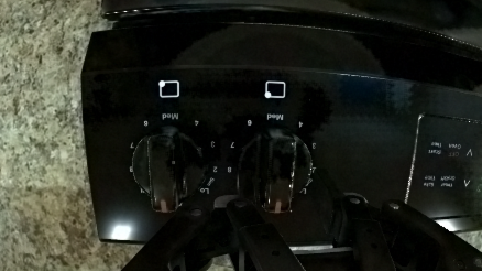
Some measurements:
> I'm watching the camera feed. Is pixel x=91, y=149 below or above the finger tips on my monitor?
Above.
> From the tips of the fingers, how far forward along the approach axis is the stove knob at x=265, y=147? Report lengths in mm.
About 19mm.
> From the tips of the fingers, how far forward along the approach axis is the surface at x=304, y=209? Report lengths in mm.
About 37mm.
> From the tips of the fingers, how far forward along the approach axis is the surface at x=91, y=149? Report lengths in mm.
About 43mm.
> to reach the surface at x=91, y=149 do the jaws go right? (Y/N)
N.
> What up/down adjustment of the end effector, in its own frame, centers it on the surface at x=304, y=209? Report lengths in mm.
41mm down.
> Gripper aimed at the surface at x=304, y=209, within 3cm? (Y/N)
N.
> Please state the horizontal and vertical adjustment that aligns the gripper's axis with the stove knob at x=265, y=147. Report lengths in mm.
8mm to the left and 15mm up.
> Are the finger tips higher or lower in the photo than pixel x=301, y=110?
Lower.
